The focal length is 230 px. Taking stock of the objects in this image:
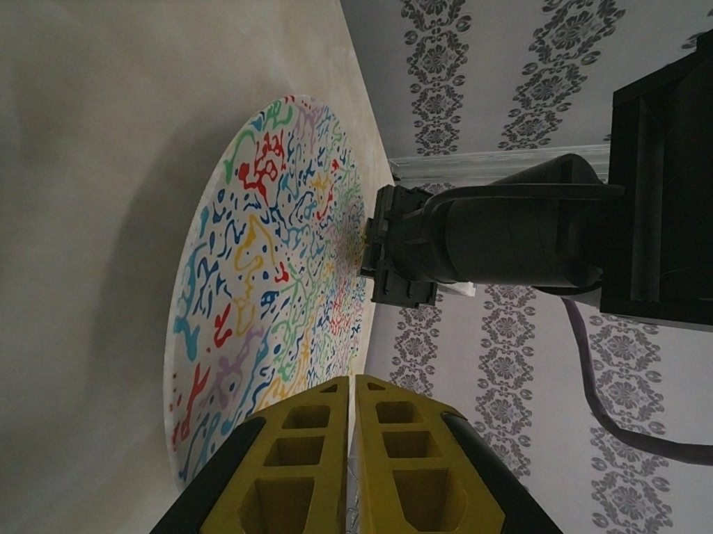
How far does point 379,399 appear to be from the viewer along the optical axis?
2.56 inches

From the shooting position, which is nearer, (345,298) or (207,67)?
(207,67)

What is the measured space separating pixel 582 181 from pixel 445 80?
0.977 feet

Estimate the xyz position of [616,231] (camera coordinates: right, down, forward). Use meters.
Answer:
(0.084, -0.012, 0.074)

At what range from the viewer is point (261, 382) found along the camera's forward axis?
0.107 meters

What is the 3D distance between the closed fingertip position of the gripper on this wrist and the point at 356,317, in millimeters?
196

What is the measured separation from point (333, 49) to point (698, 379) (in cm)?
54.6

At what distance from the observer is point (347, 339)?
0.854 ft

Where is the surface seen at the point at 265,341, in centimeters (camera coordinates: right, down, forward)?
(-4.3, 3.5, 10.8)

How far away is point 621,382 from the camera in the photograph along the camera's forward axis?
0.985 ft

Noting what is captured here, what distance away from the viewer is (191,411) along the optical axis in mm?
65

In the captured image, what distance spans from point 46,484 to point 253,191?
11.1cm

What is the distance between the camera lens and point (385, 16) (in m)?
0.250

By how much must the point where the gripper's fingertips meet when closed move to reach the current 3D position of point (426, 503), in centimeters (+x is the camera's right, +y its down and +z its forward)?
(1.4, 0.1, -4.5)

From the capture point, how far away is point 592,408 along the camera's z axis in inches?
5.54

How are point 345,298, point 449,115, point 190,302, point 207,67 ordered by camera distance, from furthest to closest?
point 449,115 > point 345,298 > point 207,67 > point 190,302

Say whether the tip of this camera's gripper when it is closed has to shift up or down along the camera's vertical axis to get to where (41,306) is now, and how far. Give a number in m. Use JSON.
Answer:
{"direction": "up", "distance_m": 0.034}

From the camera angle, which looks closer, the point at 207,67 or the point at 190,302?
the point at 190,302

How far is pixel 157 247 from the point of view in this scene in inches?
3.49

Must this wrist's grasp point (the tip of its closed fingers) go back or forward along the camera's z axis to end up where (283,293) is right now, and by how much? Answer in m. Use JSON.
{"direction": "forward", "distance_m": 0.031}

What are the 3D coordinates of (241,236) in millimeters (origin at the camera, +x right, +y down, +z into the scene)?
(-44, -11, 87)

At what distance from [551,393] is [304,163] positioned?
0.427m

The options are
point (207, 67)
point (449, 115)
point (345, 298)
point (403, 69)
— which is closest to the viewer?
point (207, 67)

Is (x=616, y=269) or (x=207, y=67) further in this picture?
(x=207, y=67)

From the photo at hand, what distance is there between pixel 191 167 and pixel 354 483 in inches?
18.76

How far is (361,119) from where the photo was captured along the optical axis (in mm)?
255

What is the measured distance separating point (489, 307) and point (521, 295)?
1.96 inches
